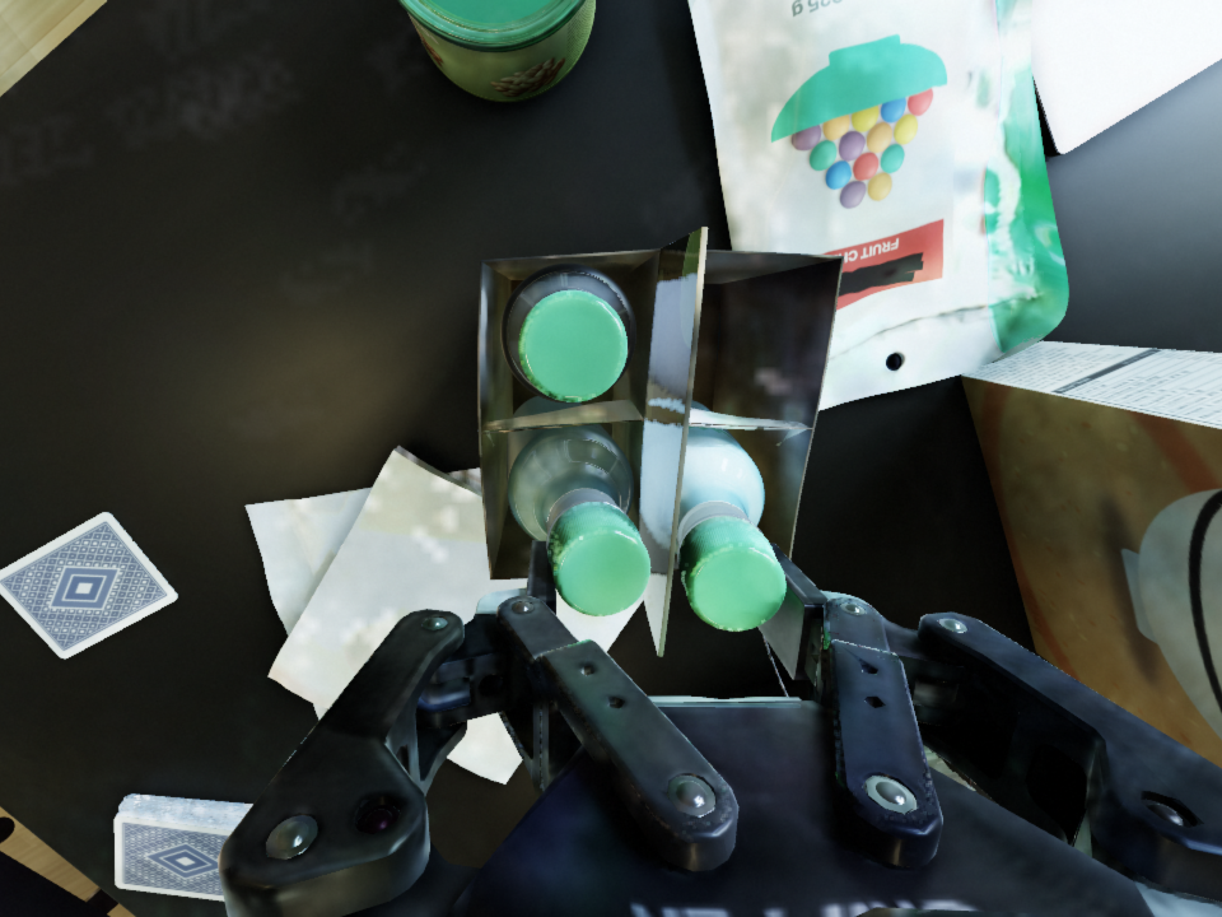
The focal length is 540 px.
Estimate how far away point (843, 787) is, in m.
0.070
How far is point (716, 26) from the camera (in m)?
0.234
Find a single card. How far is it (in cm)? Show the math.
Pixel: (71, 582)
Edge pixels: (56, 538), (110, 635)
Size in the image = sqrt((110 - 56)^2 + (635 - 538)^2) = 111 px
Actual size: about 6.5 cm
Depth = focal length * actual size / size in the image = 540 * 6.5 / 111 = 31.6 cm
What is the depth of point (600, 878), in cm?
6.4
